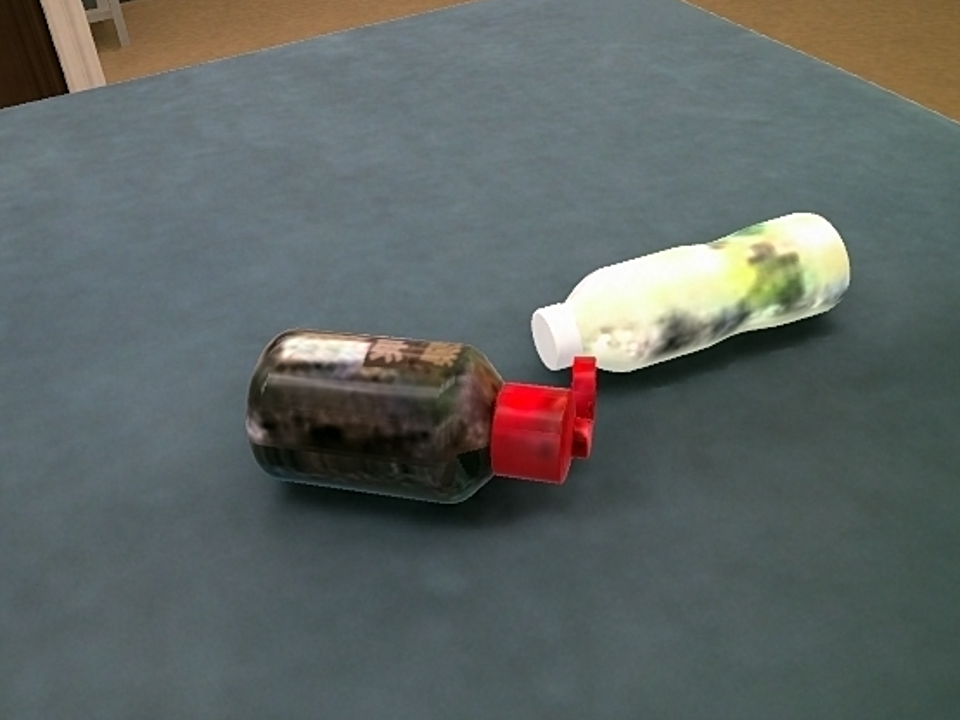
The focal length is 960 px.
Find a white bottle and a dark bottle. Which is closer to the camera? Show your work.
White bottle: at (782, 269), depth ≈ 33.7 cm
Dark bottle: at (455, 445), depth ≈ 27.7 cm
Compare the depths: 27.7 < 33.7
Answer: dark bottle
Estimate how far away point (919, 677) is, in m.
0.243
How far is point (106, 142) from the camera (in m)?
0.569
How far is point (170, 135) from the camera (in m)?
0.567
